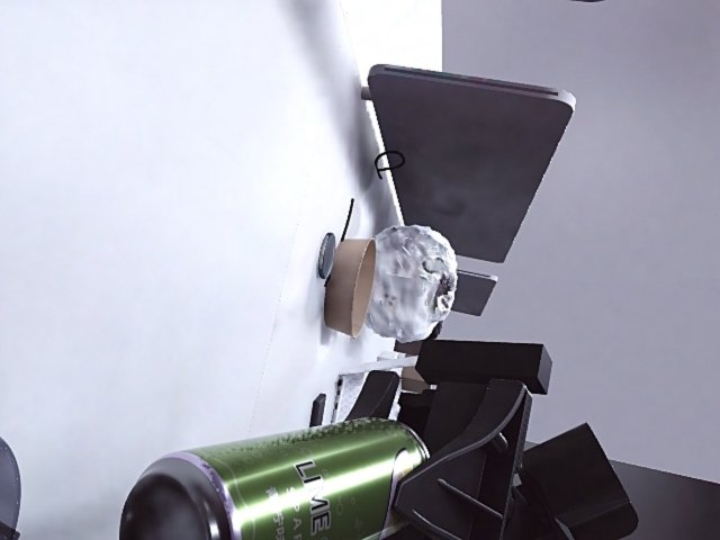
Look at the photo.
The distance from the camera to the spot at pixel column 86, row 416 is 0.402 metres.
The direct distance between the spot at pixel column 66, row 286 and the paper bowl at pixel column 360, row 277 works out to 0.840 metres.
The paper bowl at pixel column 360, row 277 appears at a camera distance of 1.181 metres.
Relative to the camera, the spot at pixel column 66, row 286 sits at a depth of 0.359 metres.
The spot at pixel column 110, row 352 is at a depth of 0.418 metres.
